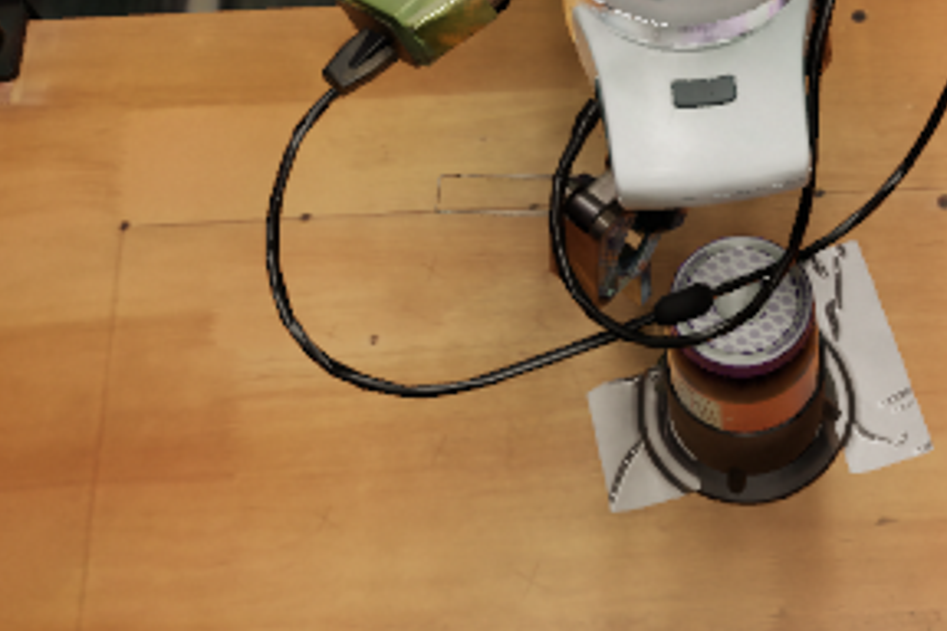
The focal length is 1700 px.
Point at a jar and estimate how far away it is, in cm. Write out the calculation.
Location: (728, 409)
Opposite edges: (677, 397), (814, 369)
Size in the image = √((814 - 677)² + (397 - 369)²) = 140 px
Physical size ≈ 6.8 cm
Distance from the camera = focal length × physical size / size in the image = 1700 × 6.8 / 140 = 82.6 cm
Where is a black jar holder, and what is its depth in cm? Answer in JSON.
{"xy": [649, 461], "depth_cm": 87.3}
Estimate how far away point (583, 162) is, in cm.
96.0
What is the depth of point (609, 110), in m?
0.547
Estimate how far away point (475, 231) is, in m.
0.942
